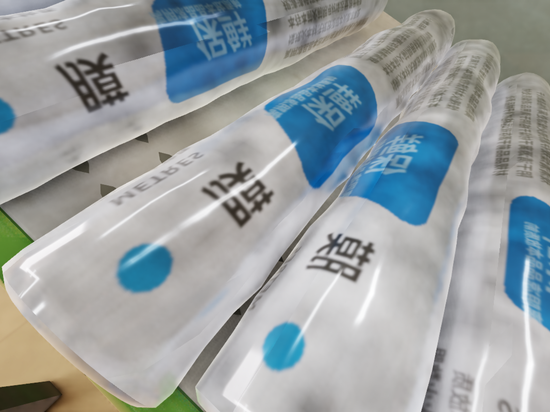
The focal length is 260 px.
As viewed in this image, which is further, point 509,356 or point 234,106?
point 234,106

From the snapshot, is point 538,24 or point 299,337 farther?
point 538,24

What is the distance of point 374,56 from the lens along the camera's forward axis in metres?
0.12

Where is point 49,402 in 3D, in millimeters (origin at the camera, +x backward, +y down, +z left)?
(-533, 404, 464)

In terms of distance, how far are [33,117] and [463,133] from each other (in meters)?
0.14

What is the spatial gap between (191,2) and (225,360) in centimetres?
11.5

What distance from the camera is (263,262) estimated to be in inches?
2.51

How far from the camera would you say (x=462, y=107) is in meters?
0.12

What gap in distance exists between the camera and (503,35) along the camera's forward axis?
10.70 inches

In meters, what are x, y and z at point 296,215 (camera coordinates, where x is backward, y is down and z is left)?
(-0.072, 0.003, -0.006)

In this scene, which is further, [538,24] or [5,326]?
[5,326]

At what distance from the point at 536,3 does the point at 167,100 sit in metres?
0.36

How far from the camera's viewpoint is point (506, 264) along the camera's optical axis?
8.2 centimetres

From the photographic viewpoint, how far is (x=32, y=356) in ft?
1.93

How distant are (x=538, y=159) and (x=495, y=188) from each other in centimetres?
3.2

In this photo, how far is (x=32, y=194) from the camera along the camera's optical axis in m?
0.09

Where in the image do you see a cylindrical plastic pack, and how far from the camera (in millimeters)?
(157, 239), 49 millimeters

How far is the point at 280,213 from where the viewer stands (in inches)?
2.61
